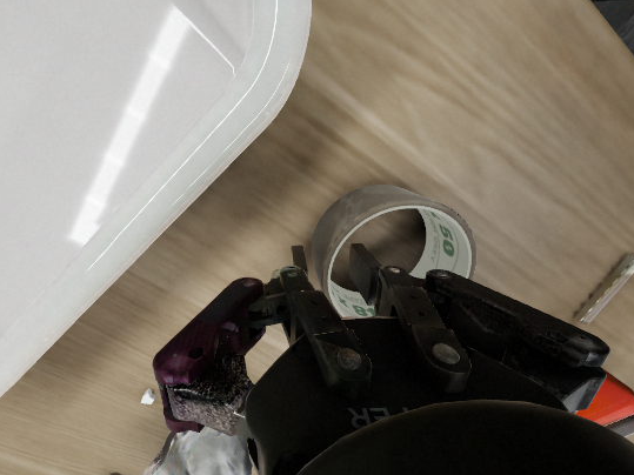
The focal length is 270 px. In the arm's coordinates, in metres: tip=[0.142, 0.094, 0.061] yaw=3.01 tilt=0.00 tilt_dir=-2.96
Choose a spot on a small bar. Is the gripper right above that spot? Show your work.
Small bar: pixel (586, 316)
Going straight down, the gripper lands at: (319, 245)
Error right in the picture ≈ 0.211 m
Error up in the picture ≈ -0.064 m
Picture right, in the arm's axes = (cos(yaw), sin(yaw)) = (cos(3.01), sin(3.01)) = (-0.991, 0.131)
Picture up, in the arm's axes = (-sin(yaw), cos(yaw)) = (-0.131, -0.991)
Move = error right × picture right + error up × picture up = 0.211 × (-0.991, 0.131) + (-0.064) × (-0.131, -0.991) = (-0.201, 0.091) m
Goal = tip + move = (0.142, 0.094) + (-0.201, 0.091) = (-0.059, 0.185) m
Length of the move = √((-0.201)² + 0.091²) = 0.221 m
Lined up (within 0.02 m)? 0.221 ≥ 0.02, so no
